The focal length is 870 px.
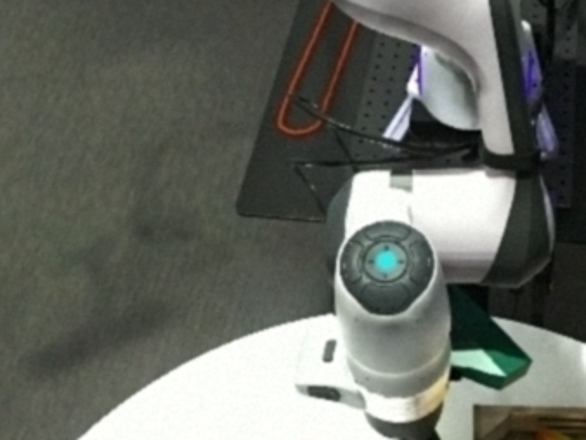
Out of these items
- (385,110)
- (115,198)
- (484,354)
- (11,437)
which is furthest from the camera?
(115,198)

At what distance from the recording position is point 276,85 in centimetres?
135.0

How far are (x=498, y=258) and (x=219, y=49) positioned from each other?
6.613ft

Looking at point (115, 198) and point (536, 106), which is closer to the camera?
point (536, 106)

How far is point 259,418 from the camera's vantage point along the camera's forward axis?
1047mm

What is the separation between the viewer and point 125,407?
108.6 centimetres

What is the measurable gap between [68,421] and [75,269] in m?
0.407

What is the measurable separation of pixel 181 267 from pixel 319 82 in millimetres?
914

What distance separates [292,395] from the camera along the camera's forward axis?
1.057 meters

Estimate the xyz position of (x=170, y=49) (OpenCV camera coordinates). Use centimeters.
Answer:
(-36.6, -51.2, 262.3)

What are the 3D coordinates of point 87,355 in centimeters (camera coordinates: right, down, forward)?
(-47.0, 31.1, 203.2)

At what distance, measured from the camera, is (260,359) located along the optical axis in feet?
3.589

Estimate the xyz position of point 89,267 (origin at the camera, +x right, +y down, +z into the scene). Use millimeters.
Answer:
(-502, 117, 2184)

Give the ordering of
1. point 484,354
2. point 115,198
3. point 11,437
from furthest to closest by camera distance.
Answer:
point 115,198, point 11,437, point 484,354

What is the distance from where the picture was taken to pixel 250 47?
2.568 metres

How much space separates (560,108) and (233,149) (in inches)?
48.91

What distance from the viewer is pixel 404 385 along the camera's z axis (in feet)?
2.256

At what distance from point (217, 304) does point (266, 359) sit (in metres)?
0.972

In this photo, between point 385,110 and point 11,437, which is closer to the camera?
point 385,110

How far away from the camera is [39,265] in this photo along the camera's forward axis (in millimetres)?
2214

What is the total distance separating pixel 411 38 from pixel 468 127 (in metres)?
0.550

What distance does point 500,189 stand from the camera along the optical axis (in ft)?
2.207
